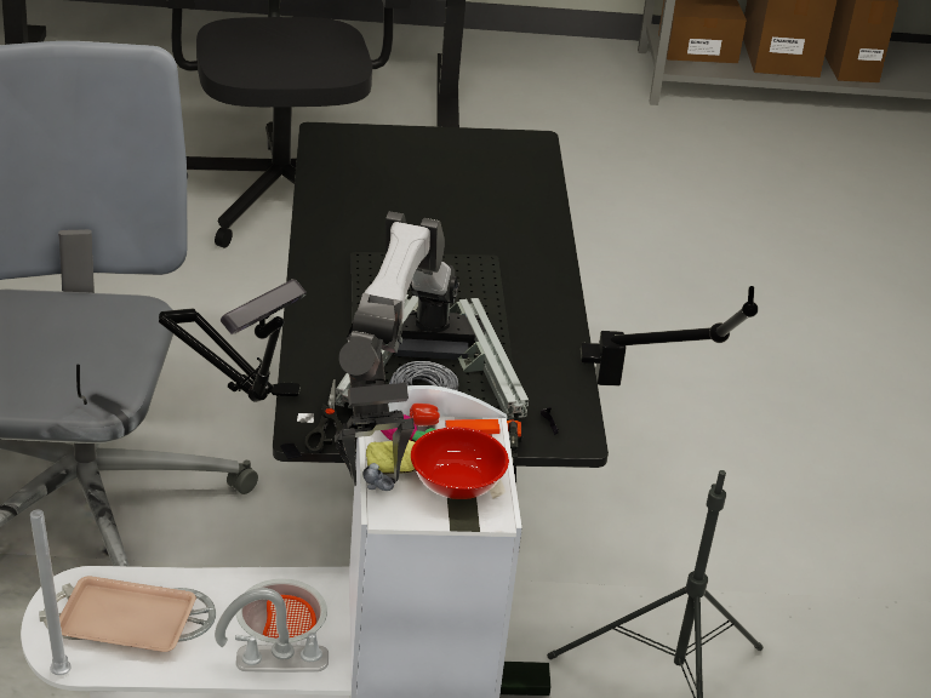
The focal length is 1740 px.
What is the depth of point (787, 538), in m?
4.064
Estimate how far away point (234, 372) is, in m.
3.203
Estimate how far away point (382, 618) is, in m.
2.859
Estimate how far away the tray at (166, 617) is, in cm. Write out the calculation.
Actual size ≈ 21.6 cm
Edge pixels: (65, 603), (185, 623)
Size in the image = √((185 − 65)² + (623 − 603)²) = 122 px
Depth = focal length × actual size / size in the image = 1740 × 21.6 / 122 = 308.1 cm
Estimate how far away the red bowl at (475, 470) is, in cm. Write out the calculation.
Actual size ≈ 15.7 cm
Edge pixels: (412, 462), (508, 462)
Size in the image = 508 − 412 = 96 px
Depth = focal length × actual size / size in the image = 1740 × 15.7 / 96 = 284.6 cm
